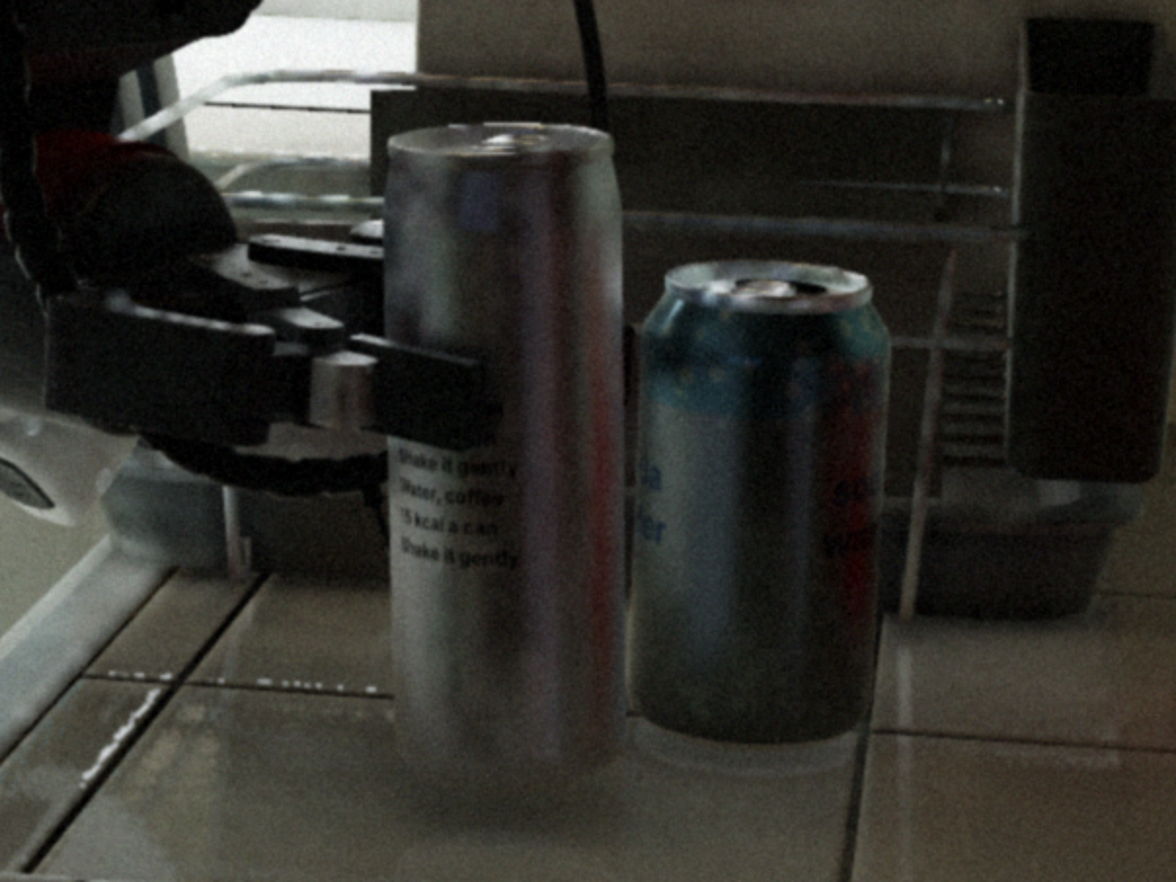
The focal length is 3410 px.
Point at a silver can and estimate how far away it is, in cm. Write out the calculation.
Pixel: (525, 504)
Edge pixels: (501, 123), (508, 793)
Span in pixels = √((508 - 501)² + (793 - 123)²) = 670 px
Actual span ≈ 16.1 cm
Depth = focal length · actual span / span in pixels = 3410 · 16.1 / 670 = 81.9 cm
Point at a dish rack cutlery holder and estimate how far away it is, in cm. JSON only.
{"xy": [1124, 157], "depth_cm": 97.7}
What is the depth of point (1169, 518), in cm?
116.6
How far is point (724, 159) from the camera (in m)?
1.29
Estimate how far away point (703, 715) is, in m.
0.89
